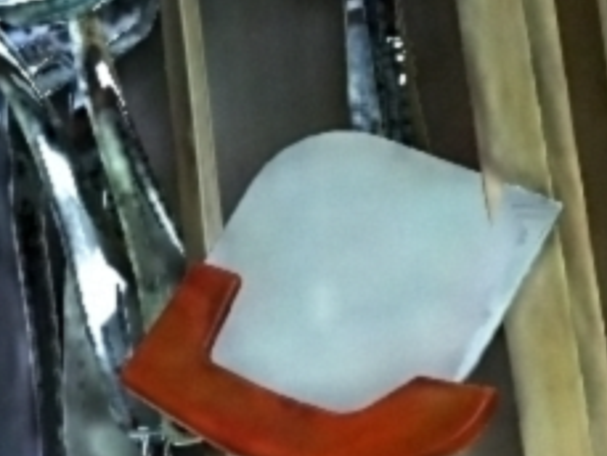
**Question:** Would the point at (75, 173) be more than 1 meter from the camera in this shot? Return a boolean.
**Answer:** false

**Question:** What distance separates the point at (170, 57) from the point at (303, 247), in metres?
**Answer:** 0.060

**Question:** Depth reading at the point at (279, 110), in metres?
**Answer:** 0.752

**Question:** I'm wondering how far the point at (75, 173) is from the point at (473, 247). Use metres.
**Answer:** 0.094

